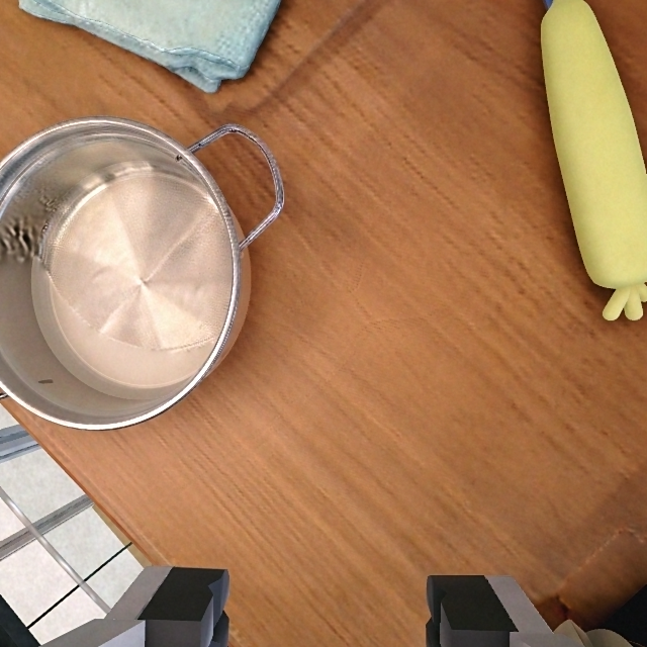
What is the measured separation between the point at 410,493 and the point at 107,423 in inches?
4.09

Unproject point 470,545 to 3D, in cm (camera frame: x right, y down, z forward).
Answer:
(5.1, 7.6, 15.1)

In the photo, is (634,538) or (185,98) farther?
(185,98)

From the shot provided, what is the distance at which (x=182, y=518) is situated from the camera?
0.553 ft

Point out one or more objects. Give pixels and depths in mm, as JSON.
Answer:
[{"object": "round metal container", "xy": [153, 272], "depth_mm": 168}, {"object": "spoon", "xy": [607, 201], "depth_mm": 129}]

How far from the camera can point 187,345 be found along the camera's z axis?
0.543 feet

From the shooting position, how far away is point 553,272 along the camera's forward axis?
14.6 cm

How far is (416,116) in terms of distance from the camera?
0.502 ft

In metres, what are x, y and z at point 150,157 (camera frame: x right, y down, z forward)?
(-0.062, -0.059, 0.157)

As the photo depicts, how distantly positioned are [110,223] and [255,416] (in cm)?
9.3

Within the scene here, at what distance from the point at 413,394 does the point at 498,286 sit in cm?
4.7

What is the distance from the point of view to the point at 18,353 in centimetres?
15.5

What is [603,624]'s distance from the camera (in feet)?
0.469

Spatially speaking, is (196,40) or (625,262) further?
(196,40)

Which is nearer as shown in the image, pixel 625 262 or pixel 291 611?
pixel 625 262

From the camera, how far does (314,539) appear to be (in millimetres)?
160

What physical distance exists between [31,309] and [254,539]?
12.2cm

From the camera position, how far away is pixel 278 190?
13.2 centimetres
